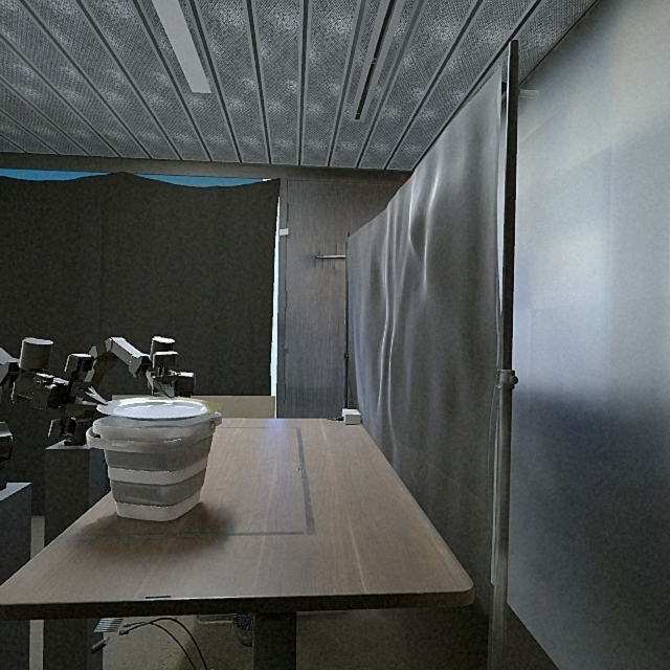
Q1. what depth is the surface at <393, 604> at
Roughly is fine.
A1. ~74 centimetres

Q2. In three-dimensional space, how far apart are the surface at <583, 498> and the white plate near <116, 408>? Roughly is fine.
A2. ~155 centimetres

Q3. What is the true 3D distance from the surface at <449, 496> to the surface at <366, 469>? Roughly is fine.
A3. ~42 centimetres

Q4. Is it more than 80 centimetres from the camera to the white plate near <116, 408>?
A4. Yep

Q5. Depth estimate for the surface at <533, 668>, please. Roughly is fine.
A5. ~183 centimetres

Q6. Check whether the distance from the camera to the surface at <366, 469> exceeds 200 centimetres.
A6. Nope

Q7. Guess how far the surface at <611, 60> is from the lens. Roughly is fine.
A7. ~157 centimetres

